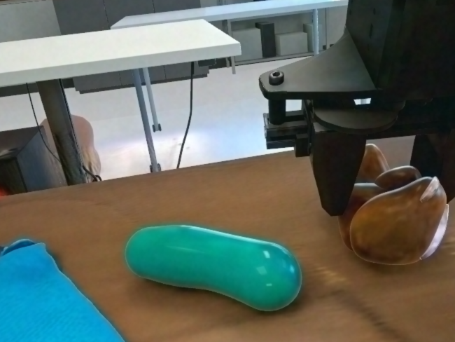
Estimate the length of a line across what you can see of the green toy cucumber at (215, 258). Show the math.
Real size ≈ 2.2 cm
Opposite edges: (207, 290), (222, 232)
Size in pixels = √((222 - 207)² + (290 - 232)²) = 60 px
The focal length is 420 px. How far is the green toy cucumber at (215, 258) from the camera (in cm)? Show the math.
Depth = focal length · real size / size in pixels = 420 · 2.2 / 60 = 15.4 cm
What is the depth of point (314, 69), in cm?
14.5
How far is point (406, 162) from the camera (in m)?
0.263
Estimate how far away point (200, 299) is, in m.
0.166
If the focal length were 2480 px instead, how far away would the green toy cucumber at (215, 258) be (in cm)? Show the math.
Depth = focal length · real size / size in pixels = 2480 · 2.2 / 60 = 90.9 cm
